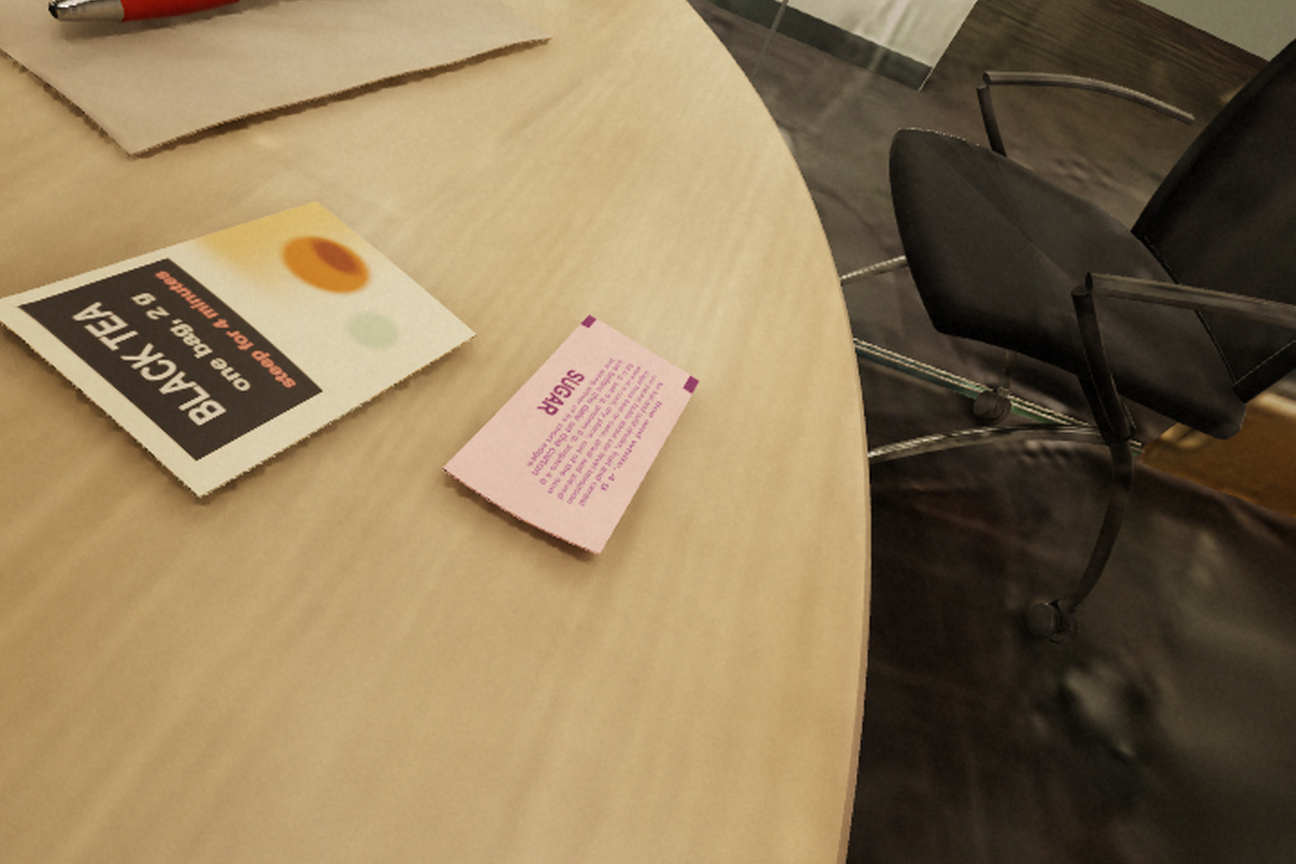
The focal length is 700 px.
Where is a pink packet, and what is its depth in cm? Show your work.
Pixel: (594, 423)
Opposite edges: (516, 394), (646, 471)
Apparent span = sqrt((646 - 516)^2 + (471 - 394)^2) = 151 px
Actual span ≈ 3.3 cm
Distance from the camera = focal length * actual span / apparent span = 700 * 3.3 / 151 = 15.3 cm
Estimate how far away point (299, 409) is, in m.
0.135
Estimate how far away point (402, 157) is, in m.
0.203
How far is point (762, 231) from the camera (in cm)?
24.0
